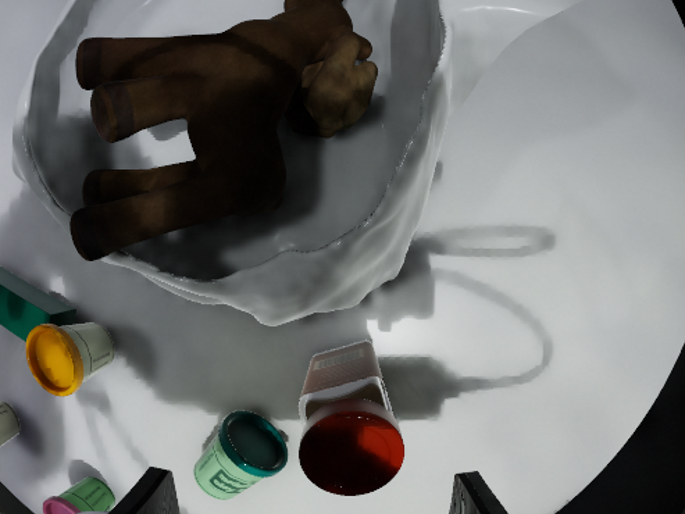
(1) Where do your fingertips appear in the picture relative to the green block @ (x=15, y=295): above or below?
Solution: below
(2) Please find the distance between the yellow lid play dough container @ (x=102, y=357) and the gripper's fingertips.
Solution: 0.199 metres
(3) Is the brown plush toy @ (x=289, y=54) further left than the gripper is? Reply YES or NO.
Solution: YES
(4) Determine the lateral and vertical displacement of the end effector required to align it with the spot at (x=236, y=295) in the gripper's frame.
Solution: left by 0.042 metres, then up by 0.053 metres
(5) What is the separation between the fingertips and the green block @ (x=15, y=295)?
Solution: 0.263 metres
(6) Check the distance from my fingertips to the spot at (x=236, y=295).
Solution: 0.109 metres
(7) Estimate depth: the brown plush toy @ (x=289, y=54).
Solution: 0.195 metres
